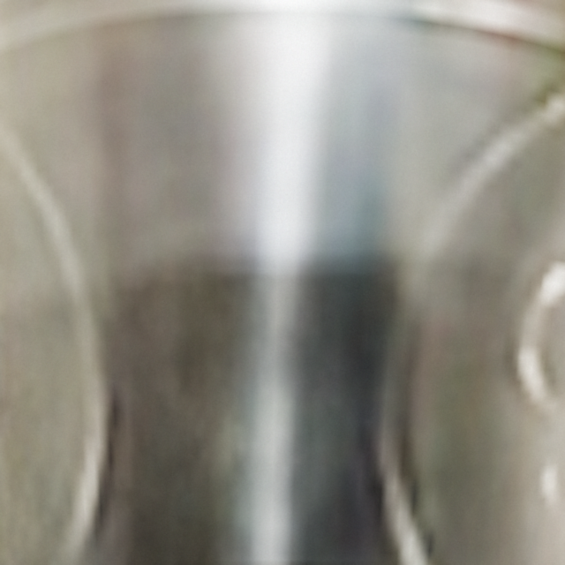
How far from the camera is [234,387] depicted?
3.7 centimetres

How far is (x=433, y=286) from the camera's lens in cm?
3.8

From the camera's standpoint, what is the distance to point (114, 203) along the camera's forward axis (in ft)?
0.126

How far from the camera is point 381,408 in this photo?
0.037 meters

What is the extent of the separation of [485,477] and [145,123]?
0.116 feet

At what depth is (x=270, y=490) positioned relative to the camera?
37 millimetres

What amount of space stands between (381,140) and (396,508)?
26 mm

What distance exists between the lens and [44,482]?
0.140 ft

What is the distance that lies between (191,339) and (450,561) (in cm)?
2.5

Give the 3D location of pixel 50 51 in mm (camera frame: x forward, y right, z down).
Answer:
(40, -17, -17)

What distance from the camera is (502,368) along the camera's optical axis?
4.0 centimetres

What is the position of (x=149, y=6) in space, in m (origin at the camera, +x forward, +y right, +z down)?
(0.037, -0.009, -0.019)

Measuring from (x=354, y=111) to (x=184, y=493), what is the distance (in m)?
0.029

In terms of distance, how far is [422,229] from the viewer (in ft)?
0.122

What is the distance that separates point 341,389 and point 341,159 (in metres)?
0.016

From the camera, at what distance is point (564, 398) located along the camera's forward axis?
0.043 metres

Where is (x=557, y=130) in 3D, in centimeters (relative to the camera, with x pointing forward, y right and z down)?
(4.0, 2.0, -1.1)

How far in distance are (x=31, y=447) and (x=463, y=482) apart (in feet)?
0.110
